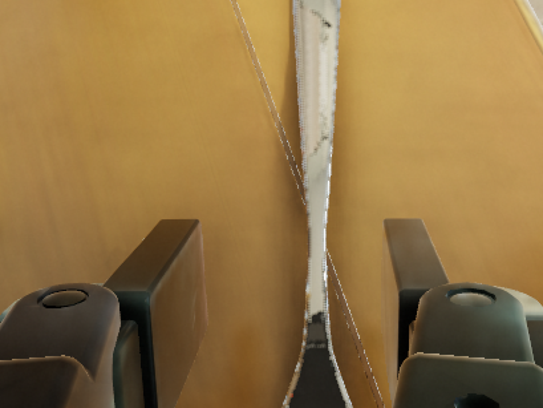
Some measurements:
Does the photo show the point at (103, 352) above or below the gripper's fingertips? Below
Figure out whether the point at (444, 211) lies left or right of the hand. right
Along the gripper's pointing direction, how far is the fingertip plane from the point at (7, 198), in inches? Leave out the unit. 2.2
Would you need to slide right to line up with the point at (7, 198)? No
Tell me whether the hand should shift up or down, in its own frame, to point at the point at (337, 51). up
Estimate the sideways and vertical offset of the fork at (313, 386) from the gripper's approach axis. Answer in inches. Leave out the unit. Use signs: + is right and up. 0.1, -1.4
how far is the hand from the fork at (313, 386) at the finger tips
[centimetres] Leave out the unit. 4.3
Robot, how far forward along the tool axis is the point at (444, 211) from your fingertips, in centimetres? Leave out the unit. 5.4
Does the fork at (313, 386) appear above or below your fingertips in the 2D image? Below
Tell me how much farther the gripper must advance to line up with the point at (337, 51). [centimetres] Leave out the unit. 7.7
